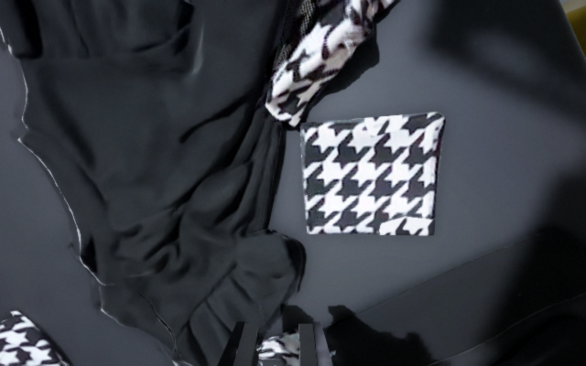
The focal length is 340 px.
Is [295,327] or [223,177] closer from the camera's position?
[223,177]

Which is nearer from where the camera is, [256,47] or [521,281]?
[256,47]

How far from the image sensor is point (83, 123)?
0.766ft

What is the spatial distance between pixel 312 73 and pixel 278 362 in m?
0.217

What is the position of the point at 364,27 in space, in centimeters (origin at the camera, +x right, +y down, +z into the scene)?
(3.8, -8.1, 17.5)

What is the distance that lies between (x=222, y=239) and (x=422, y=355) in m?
0.170

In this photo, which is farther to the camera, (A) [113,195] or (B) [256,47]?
(A) [113,195]

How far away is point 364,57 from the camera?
208mm

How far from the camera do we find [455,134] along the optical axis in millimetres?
212

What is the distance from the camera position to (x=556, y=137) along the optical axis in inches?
8.14

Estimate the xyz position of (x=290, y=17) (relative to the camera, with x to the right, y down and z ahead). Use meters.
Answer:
(-0.001, -0.090, 0.183)

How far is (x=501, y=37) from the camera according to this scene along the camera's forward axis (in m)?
0.198

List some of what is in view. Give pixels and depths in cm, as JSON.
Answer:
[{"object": "crumpled houndstooth garment", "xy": [344, 24], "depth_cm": 17.9}, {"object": "houndstooth fabric square", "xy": [341, 188], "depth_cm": 22.3}]

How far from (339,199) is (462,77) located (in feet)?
0.350

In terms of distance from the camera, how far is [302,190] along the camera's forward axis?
230mm

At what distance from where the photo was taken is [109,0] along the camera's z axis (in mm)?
198

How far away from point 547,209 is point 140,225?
0.884 ft

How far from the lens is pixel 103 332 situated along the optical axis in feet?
0.898
